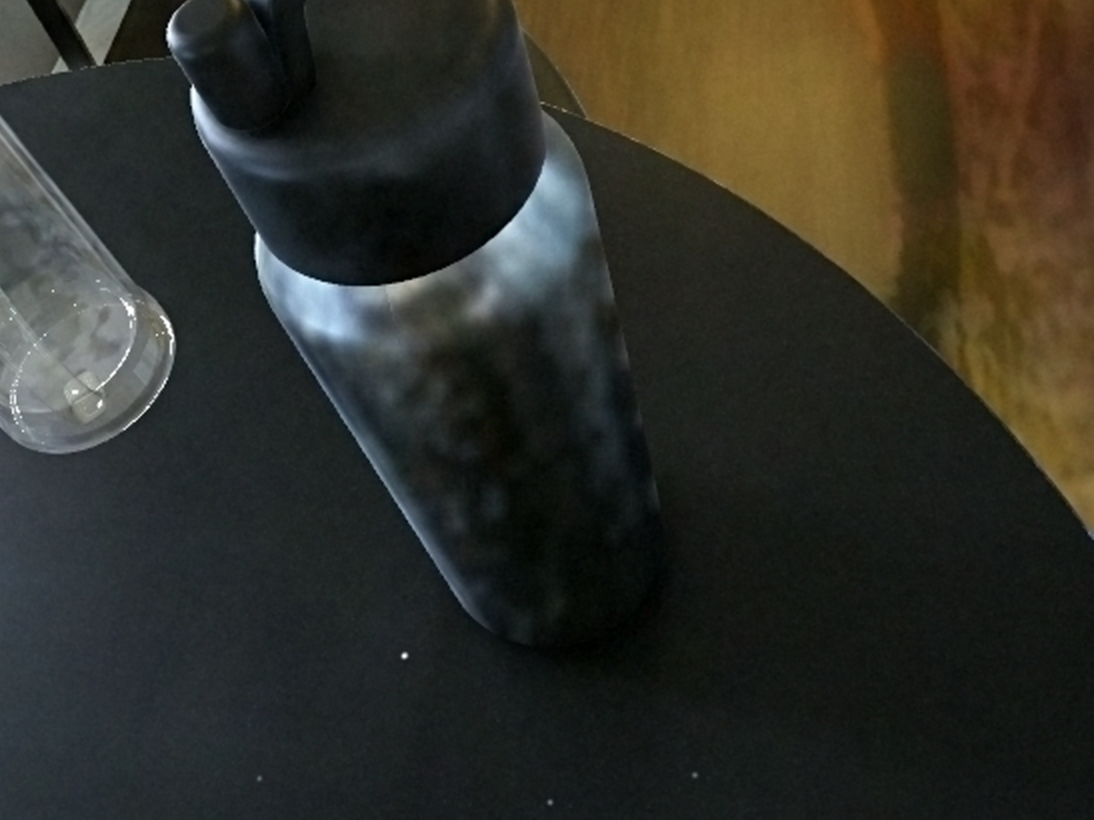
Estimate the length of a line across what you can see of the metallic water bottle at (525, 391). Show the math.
True span ~ 7.9 cm
Endpoints: (368, 459), (625, 349)
Apparent span = sqrt((625 - 368)**2 + (459 - 349)**2) = 280 px
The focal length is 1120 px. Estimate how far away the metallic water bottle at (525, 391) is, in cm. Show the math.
Depth = focal length * true span / apparent span = 1120 * 7.9 / 280 = 31.6 cm
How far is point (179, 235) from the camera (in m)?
0.59
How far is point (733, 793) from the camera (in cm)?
37.9
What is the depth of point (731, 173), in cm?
151.3
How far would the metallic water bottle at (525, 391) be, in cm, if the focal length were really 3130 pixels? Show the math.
Depth = focal length * true span / apparent span = 3130 * 7.9 / 280 = 88.3 cm
